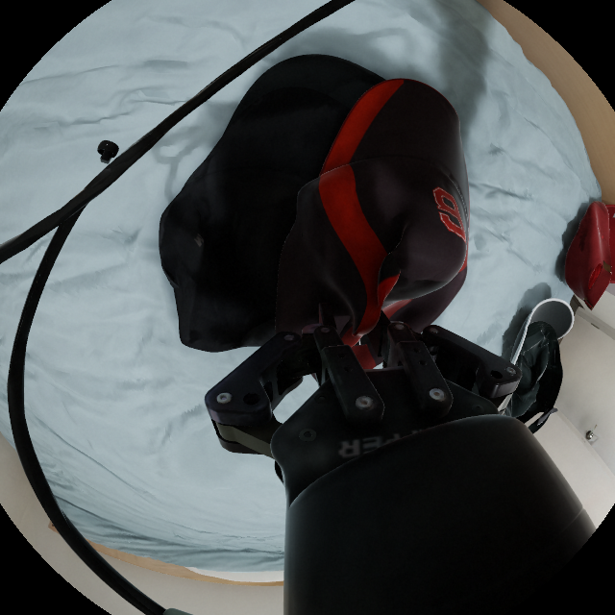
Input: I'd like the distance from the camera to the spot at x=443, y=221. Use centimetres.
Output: 13.0 centimetres
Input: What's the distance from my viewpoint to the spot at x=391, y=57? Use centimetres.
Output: 13.9 centimetres
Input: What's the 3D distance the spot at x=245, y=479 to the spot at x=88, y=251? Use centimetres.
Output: 44.8 centimetres
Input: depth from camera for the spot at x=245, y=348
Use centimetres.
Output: 25.6 centimetres
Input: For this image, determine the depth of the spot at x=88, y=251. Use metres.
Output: 0.200 metres
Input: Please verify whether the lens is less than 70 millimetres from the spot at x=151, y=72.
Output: nope
